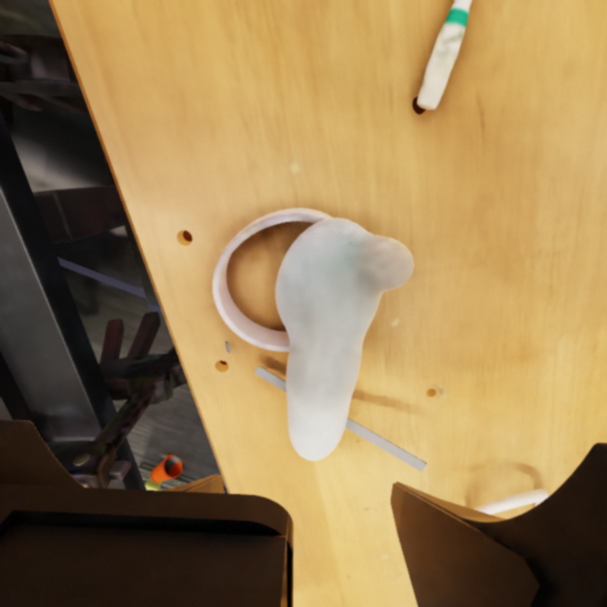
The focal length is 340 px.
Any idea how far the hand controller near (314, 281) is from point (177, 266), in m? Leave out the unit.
0.084
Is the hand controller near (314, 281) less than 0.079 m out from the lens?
No.
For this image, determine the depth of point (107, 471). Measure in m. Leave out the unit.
0.200
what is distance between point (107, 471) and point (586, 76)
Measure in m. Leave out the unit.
0.315
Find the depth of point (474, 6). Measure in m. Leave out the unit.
0.138
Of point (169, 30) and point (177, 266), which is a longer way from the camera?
point (177, 266)
